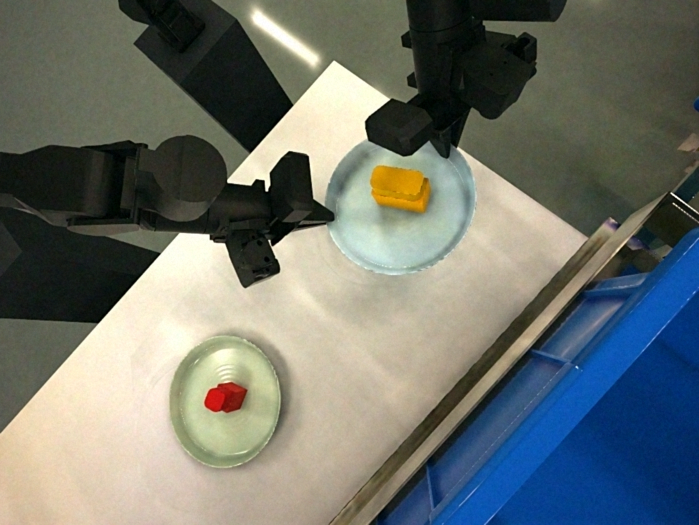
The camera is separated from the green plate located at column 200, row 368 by 60 cm.
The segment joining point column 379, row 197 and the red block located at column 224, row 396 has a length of 33 cm.
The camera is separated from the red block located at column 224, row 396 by 52 cm.
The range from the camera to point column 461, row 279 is 54 cm.
